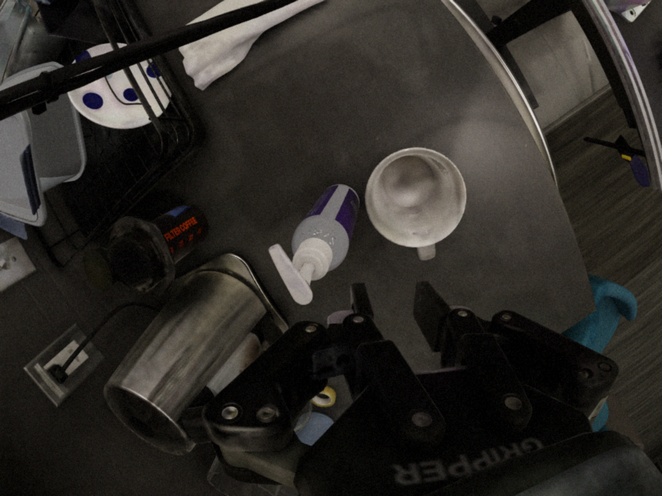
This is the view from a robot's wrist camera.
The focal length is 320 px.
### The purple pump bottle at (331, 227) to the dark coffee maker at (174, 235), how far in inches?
about 8.5in

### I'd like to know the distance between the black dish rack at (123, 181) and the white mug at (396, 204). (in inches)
about 15.6in

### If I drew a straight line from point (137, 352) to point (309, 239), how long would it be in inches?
about 9.1in

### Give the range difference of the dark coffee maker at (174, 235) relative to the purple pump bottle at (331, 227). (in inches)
about 4.2in

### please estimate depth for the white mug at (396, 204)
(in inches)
about 14.4in

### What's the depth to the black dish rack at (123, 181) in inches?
about 16.0in

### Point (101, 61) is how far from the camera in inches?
about 3.1in

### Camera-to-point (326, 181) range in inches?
about 14.9in

